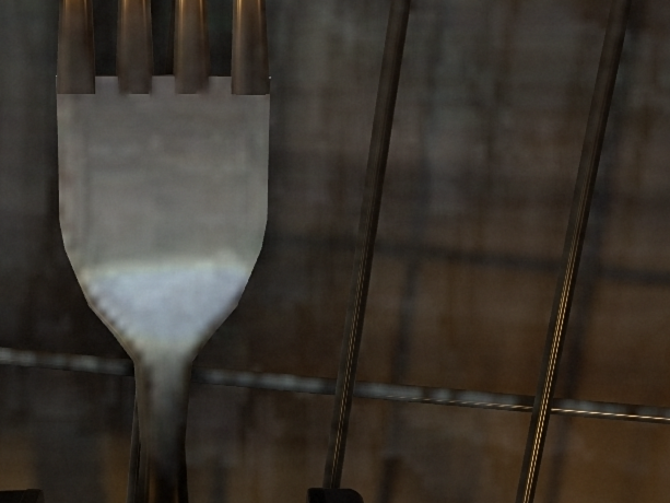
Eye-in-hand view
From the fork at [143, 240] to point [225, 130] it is 1.7cm.
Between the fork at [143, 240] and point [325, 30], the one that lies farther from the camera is point [325, 30].
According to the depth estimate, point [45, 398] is 19.0cm from the camera.
